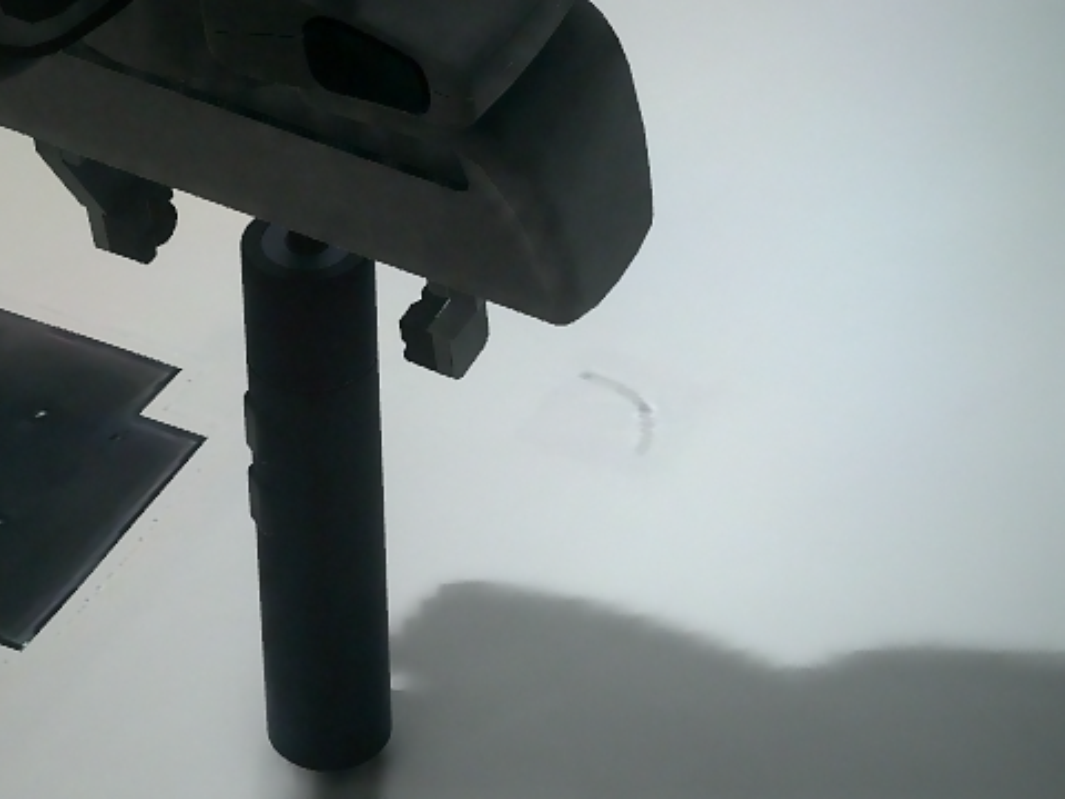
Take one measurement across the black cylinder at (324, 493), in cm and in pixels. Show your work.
Actual size ≈ 3.5 cm
Endpoints: (248, 496), (383, 491)
Apparent size = √((383 - 248)² + (496 - 491)²) = 135 px
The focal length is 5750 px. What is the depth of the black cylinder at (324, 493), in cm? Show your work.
Distance from the camera = focal length × actual size / apparent size = 5750 × 3.5 / 135 = 149.1 cm
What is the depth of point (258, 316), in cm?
144.9
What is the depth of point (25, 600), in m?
1.606
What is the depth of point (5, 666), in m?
1.586
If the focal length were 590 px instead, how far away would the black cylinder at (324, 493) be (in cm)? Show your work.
Distance from the camera = focal length × actual size / apparent size = 590 × 3.5 / 135 = 15.3 cm
